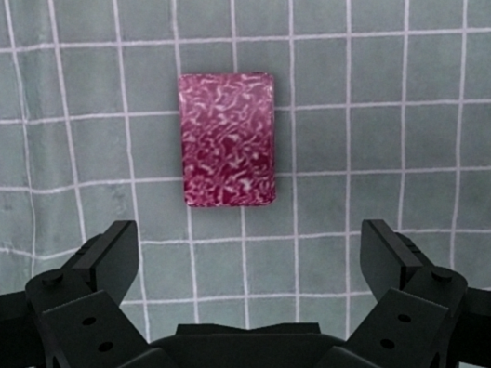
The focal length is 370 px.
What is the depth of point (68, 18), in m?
0.237
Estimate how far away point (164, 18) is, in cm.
24.4
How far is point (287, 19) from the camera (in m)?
0.246
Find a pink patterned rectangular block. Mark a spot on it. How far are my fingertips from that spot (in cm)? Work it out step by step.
Where the fingertips would meet: at (250, 236), depth ≈ 14.8 cm
Pink patterned rectangular block: at (211, 134), depth ≈ 24.3 cm
Ahead = object depth - fingertip depth = 24.3 - 14.8 = 9.5 cm
Right of the fingertips ≈ -2.8 cm
Down from the fingertips ≈ -4.1 cm
Total distance = √(ahead² + right² + down²) = √(9.5² + (-2.8)² + (-4.1)²) = 10.7 cm
